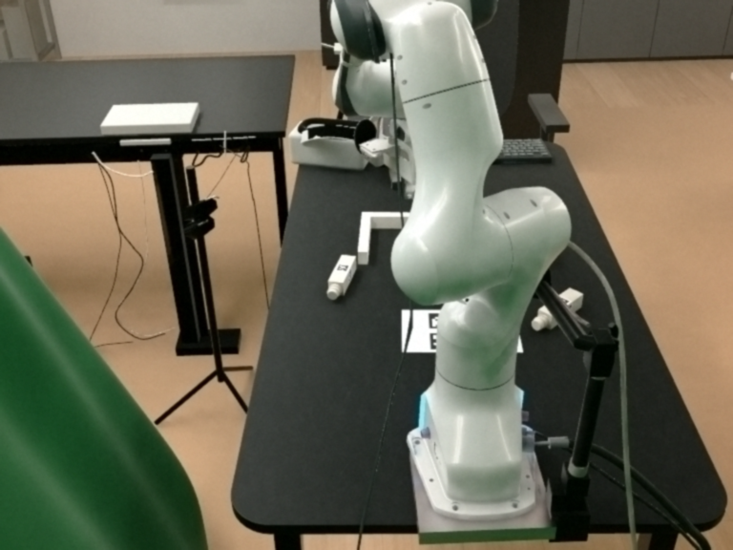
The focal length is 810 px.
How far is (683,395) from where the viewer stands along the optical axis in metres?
2.414

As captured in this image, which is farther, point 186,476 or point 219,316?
point 219,316

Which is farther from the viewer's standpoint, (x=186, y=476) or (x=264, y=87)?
(x=264, y=87)

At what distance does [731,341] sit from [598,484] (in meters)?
1.702

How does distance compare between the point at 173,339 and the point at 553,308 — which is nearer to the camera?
the point at 553,308

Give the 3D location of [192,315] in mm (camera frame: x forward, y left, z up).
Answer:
(2561, 548, -128)

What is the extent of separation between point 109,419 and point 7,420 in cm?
40.8

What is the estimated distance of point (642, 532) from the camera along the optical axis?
1107 millimetres

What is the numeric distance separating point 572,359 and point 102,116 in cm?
162.4

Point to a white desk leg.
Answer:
(343,268)

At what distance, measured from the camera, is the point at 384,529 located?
111.0 centimetres

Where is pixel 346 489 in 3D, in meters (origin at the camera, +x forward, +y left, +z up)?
(1.159, 0.028, -0.305)

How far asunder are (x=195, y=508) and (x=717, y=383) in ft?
5.221

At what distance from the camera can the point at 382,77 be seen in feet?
4.640

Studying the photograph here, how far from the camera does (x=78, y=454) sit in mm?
1322

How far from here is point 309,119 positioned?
81.98 inches

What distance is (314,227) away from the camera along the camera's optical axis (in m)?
1.804

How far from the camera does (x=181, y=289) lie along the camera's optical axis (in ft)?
8.228
